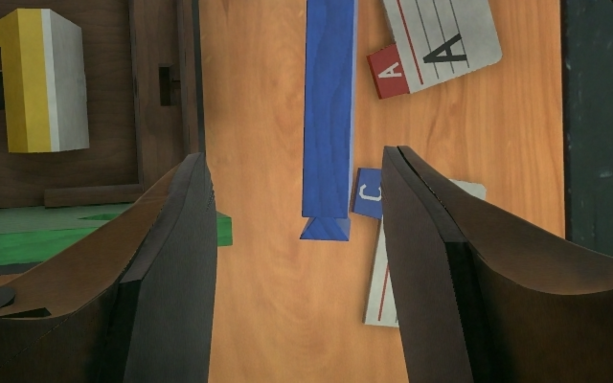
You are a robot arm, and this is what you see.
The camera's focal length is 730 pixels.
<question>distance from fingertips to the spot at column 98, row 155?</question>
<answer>20 centimetres</answer>
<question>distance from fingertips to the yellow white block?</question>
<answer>16 centimetres</answer>
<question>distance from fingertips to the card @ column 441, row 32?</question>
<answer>27 centimetres</answer>
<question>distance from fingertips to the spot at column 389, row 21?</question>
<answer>26 centimetres</answer>
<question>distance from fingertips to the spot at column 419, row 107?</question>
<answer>26 centimetres</answer>
